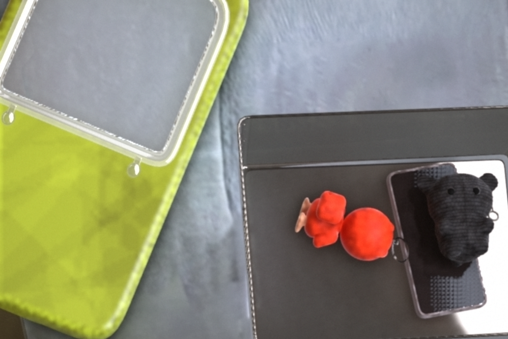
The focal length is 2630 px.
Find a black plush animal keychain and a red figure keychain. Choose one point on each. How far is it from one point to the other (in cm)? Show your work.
Black plush animal keychain: pixel (463, 225), depth ≈ 237.5 cm
Red figure keychain: pixel (358, 239), depth ≈ 238.0 cm
Difference in the image plane ≈ 9.5 cm
Depth difference = 238.0 − 237.5 = 0.5 cm
Straight-line distance = √(difference in the image plane² + depth difference²) = √(9.5² + 0.5²) = 9.5 cm
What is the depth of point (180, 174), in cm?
239.1
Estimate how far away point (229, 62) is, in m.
2.432
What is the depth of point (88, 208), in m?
2.368
